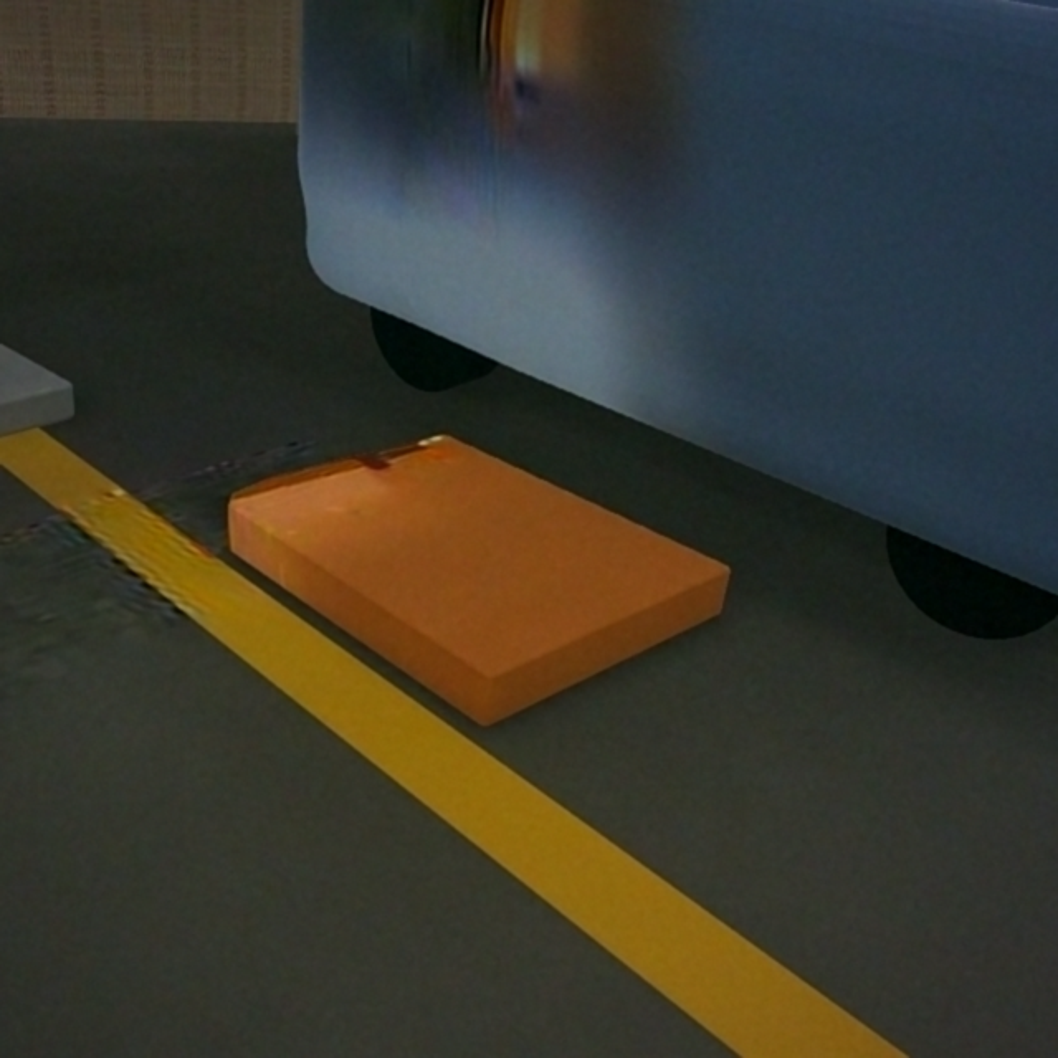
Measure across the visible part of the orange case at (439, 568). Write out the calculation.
Actual span ≈ 26.3 cm
Edge pixels: (256, 483), (629, 657)
Span in pixels = √((629 − 256)² + (657 − 483)²) = 412 px
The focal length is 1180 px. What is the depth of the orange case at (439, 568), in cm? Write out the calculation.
Distance = focal length × actual span ÷ span in pixels = 1180 × 26.3 ÷ 412 = 75.3 cm
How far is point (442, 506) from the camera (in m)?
0.76
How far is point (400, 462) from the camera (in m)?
0.81
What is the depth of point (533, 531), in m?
0.74
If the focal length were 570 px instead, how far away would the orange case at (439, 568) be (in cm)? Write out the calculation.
Distance = focal length × actual span ÷ span in pixels = 570 × 26.3 ÷ 412 = 36.4 cm
